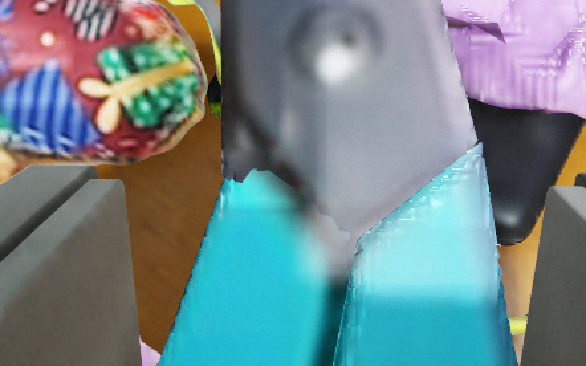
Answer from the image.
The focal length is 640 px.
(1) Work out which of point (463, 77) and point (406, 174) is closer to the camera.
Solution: point (406, 174)
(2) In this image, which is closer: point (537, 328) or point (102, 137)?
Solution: point (537, 328)
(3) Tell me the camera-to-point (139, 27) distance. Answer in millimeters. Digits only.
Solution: 155
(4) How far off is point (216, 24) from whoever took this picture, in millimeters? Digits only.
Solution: 163
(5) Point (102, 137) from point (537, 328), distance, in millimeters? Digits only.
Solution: 118
